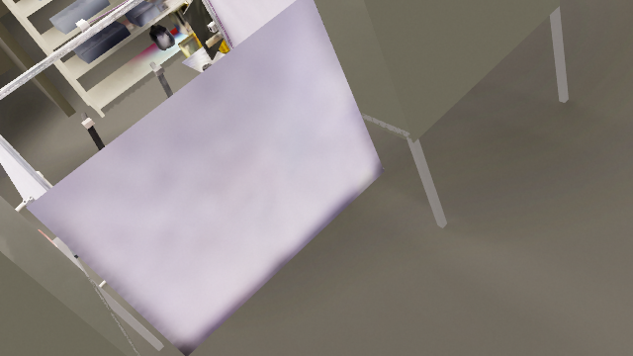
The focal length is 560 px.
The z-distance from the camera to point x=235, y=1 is 2.71 m.
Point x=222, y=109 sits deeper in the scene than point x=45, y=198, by 0.27 m.
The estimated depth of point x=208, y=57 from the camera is 3.35 m.
